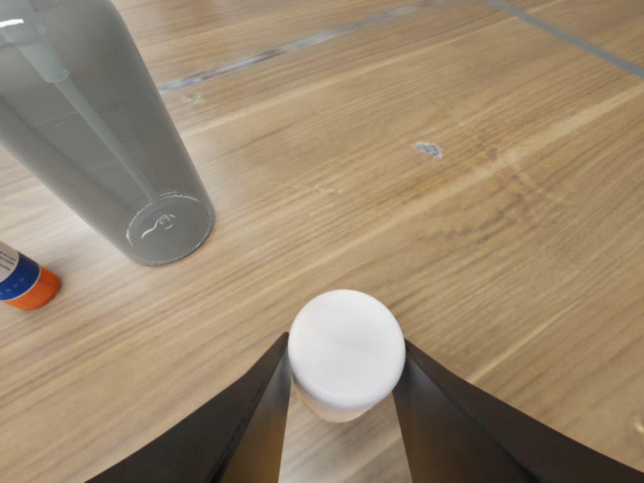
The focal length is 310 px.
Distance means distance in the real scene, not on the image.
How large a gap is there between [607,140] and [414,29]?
0.802 feet

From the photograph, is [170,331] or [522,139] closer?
[170,331]

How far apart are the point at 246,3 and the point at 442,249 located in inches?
17.00

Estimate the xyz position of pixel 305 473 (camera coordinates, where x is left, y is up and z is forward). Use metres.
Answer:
(0.008, -0.113, 0.151)

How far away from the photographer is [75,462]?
0.505 feet

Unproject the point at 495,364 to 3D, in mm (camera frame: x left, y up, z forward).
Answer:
(-99, -70, 177)

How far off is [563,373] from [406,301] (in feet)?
0.301

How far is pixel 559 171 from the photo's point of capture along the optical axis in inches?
10.06

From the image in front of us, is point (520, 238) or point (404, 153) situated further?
point (404, 153)

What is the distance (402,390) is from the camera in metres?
0.091

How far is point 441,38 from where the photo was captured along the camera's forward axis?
370 mm

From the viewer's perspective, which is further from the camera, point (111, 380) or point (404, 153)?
point (404, 153)

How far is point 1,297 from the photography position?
0.579ft

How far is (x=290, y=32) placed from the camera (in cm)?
38.1

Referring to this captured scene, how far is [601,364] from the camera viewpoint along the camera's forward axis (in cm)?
17.6

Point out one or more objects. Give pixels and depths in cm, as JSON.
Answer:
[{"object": "white bottle cap", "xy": [334, 331], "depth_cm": 8.7}]

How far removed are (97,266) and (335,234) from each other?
0.164m

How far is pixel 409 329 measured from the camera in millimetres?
188
